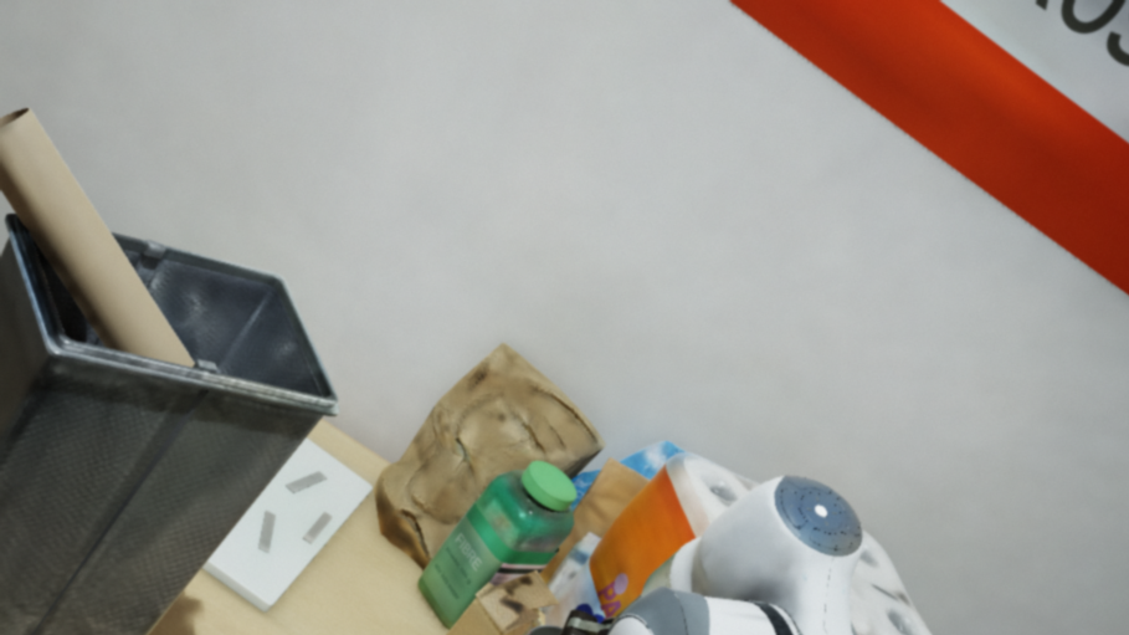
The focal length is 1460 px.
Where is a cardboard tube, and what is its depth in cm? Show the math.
Pixel: (72, 213)
Endpoints: (54, 269), (110, 233)
Size in pixels = sqrt((110 - 54)^2 + (269 - 233)^2) = 67 px
Actual size ≈ 4.4 cm
Distance from the camera = focal length * actual size / size in pixels = 1460 * 4.4 / 67 = 95.9 cm
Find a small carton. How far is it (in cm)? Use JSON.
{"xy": [506, 608], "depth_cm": 148.1}
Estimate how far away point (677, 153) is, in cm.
157.3
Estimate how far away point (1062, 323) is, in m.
1.63
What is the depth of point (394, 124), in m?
1.58
